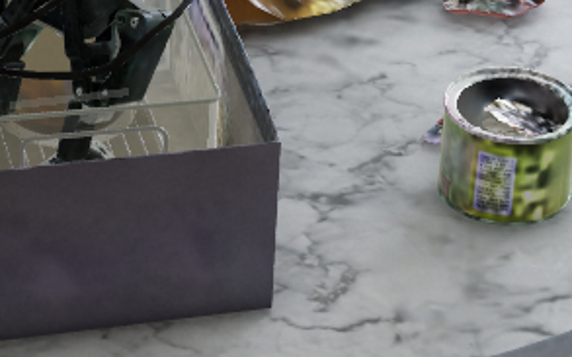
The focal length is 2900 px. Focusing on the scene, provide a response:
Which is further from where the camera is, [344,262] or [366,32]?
[366,32]

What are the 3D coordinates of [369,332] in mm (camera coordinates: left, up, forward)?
(-48, -89, 1670)

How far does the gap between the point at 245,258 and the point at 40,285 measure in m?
0.119

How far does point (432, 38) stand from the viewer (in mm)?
1952

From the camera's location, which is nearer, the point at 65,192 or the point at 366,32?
the point at 65,192

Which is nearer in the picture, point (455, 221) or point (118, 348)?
point (118, 348)

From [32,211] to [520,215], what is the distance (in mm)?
325

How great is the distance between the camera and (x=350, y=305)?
1.692m

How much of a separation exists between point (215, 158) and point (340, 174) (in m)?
0.205

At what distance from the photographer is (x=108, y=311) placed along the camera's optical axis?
165.6 centimetres

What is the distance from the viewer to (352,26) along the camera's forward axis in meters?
1.960

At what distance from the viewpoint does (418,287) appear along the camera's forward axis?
170.9 cm

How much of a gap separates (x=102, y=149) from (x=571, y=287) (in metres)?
0.301

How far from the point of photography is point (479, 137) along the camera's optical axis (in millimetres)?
1740

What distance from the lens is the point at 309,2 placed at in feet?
6.406

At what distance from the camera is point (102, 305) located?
5.421ft

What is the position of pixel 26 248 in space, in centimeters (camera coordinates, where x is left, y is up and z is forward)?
(14.5, -3.9, 161.7)
